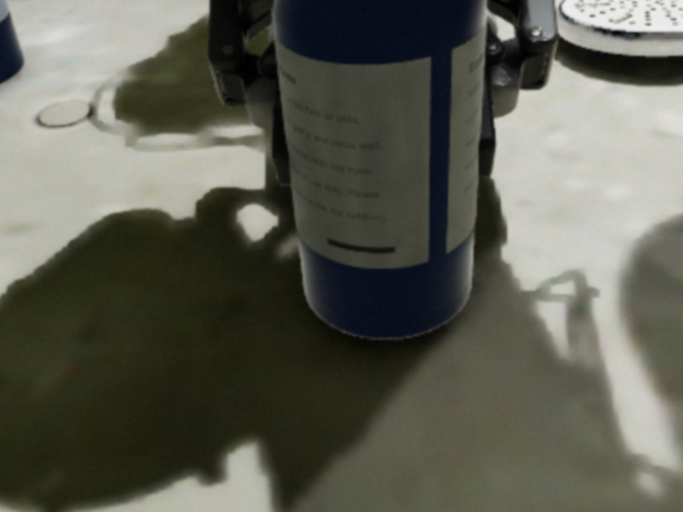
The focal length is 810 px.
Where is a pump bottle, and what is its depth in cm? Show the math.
Pixel: (357, 119)
Endpoints: (285, 130), (480, 130)
Span in the image = 480 - 285 = 195 px
True span ~ 6.8 cm
Distance from the camera = focal length * true span / span in the image = 810 * 6.8 / 195 = 28.2 cm
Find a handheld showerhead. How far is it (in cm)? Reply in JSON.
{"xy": [677, 24], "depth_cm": 45.9}
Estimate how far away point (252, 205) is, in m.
0.409
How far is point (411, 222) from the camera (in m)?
0.286
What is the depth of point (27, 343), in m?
0.342
